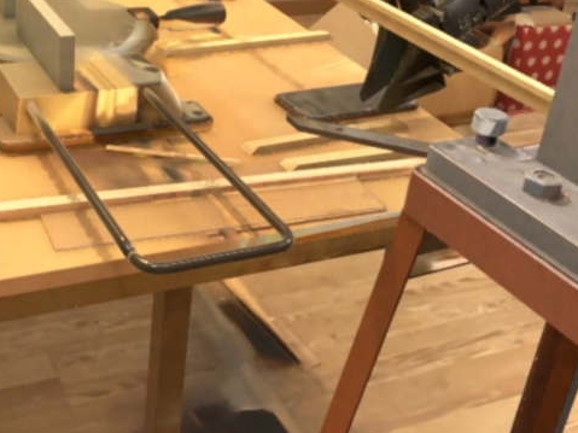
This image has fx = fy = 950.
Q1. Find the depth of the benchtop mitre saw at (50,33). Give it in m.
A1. 1.0

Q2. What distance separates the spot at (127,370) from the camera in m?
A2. 1.9

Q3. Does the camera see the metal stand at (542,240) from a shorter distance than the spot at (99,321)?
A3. yes

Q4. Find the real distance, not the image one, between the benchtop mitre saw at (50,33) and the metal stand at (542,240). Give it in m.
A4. 0.6

